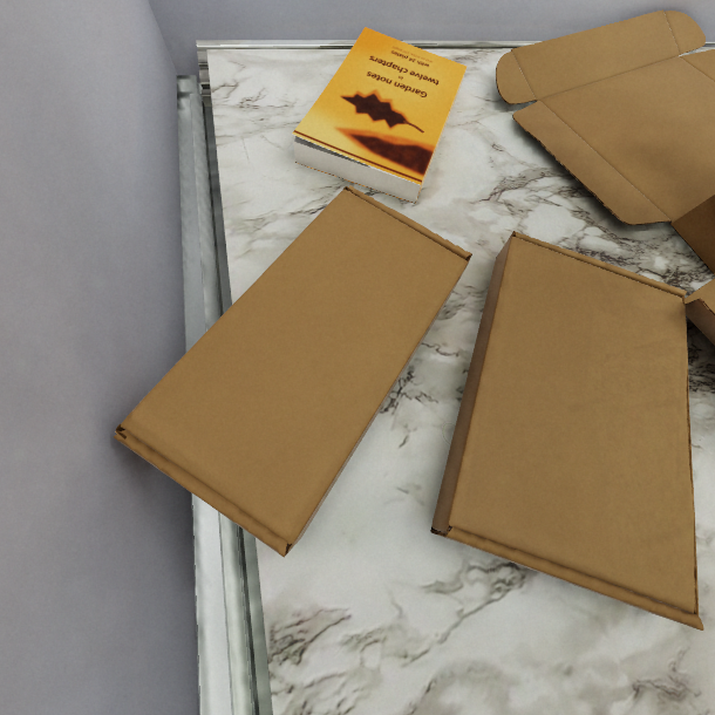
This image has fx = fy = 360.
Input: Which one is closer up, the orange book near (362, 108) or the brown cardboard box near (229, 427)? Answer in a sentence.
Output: The brown cardboard box is closer.
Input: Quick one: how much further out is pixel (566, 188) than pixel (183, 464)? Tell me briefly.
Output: By about 148 mm.
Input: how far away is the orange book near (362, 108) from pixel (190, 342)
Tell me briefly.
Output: Roughly 241 mm.
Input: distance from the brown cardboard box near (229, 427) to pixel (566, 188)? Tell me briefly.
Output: Roughly 344 mm in a straight line.
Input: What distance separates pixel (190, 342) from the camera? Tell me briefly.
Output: Looks like 289 mm.
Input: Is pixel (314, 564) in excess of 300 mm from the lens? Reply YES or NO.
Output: NO
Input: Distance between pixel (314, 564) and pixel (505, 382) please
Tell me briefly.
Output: 144 mm or so.
